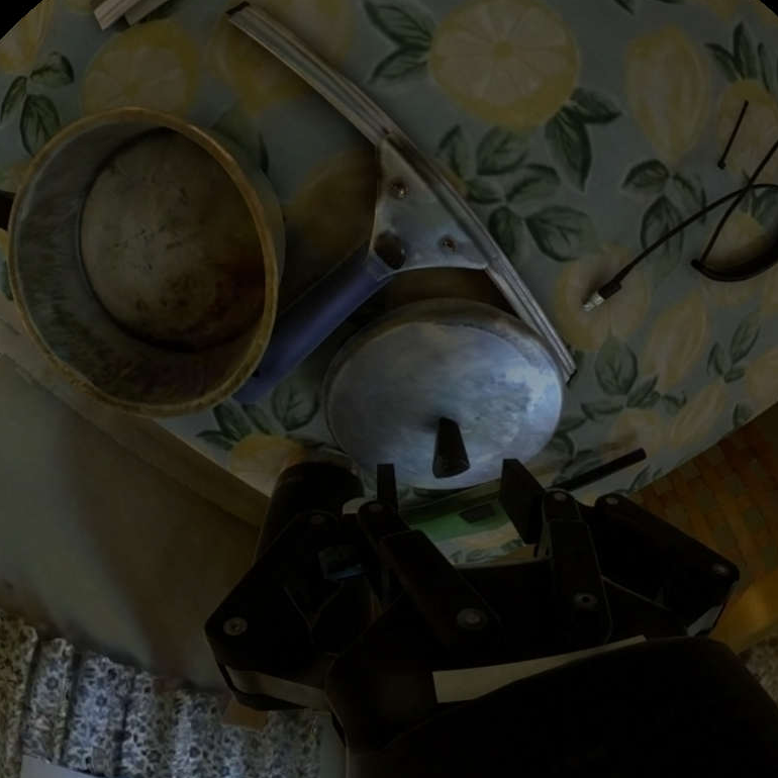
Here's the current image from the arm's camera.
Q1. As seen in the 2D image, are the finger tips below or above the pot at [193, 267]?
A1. The finger tips appear below the pot at [193, 267] in the 2D image.

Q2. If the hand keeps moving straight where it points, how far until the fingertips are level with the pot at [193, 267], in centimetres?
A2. That'd be 6.1 centimetres.

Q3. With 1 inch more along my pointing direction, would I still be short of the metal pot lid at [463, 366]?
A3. yes

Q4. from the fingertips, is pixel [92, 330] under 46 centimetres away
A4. yes

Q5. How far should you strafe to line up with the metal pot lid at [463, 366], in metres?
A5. Looks like 0.016 metres right.

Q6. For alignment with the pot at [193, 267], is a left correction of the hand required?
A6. yes

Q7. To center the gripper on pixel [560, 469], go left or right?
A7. Hmm, right.

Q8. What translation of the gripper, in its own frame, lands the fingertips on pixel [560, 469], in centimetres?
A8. The gripper should go 13.1 centimetres right, 6.1 centimetres down and 13.9 centimetres forward.

